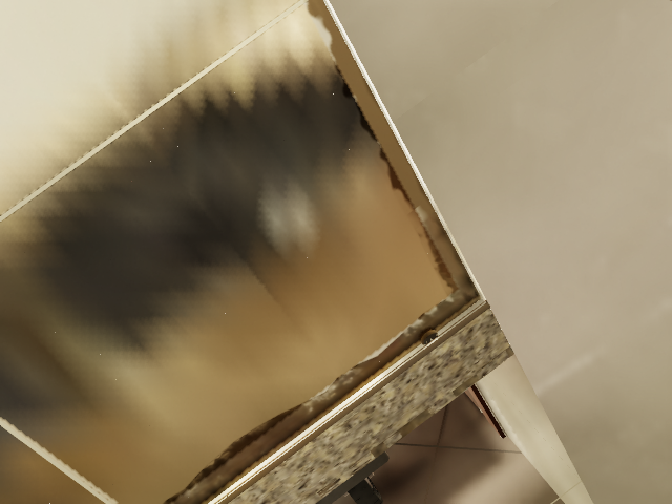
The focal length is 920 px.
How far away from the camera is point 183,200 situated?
2.745 feet

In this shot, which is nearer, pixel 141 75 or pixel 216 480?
pixel 141 75

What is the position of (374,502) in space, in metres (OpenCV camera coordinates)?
(0.082, 0.536, 1.979)

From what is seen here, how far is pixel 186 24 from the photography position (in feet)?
2.45

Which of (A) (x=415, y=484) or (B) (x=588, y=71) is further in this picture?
(B) (x=588, y=71)

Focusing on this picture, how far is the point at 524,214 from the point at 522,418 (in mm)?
970

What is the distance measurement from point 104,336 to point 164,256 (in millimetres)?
99

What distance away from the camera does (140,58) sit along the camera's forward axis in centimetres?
74.6

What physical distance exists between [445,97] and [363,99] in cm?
207.8

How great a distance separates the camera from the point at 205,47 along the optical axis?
0.77 m

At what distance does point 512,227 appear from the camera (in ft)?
7.98

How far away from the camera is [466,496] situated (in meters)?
2.00

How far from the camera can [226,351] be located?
0.96 metres

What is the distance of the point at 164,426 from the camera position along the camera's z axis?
979mm

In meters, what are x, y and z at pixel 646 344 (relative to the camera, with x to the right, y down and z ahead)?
(0.687, 0.206, 2.048)

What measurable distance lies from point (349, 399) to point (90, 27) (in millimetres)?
546
